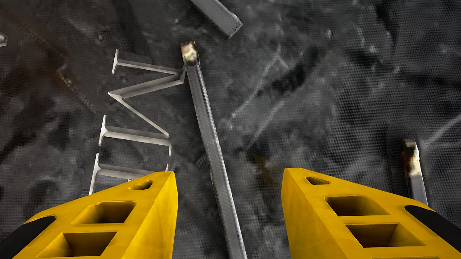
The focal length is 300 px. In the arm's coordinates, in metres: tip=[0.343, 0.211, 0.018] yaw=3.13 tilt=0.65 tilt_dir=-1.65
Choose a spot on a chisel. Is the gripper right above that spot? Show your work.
Chisel: at (229, 214)
Where the gripper would land: (225, 172)
Gap right in the picture ≈ 0.001 m
Gap up in the picture ≈ -0.018 m
Picture right, in the arm's axes = (cos(yaw), sin(yaw)) = (cos(3.13), sin(3.13)) = (-1.000, 0.012)
Picture up, in the arm's axes = (-sin(yaw), cos(yaw)) = (-0.012, -1.000)
Move = gap right × picture right + gap up × picture up = 0.001 × (-1.000, 0.012) + (-0.018) × (-0.012, -1.000) = (-0.001, 0.018) m
New position = tip + move = (0.343, 0.211) + (-0.001, 0.018) = (0.342, 0.229) m
Length of the move = √((-0.001)² + 0.018²) = 0.018 m
Lined up (within 0.02 m)? 0.018 < 0.02, so yes
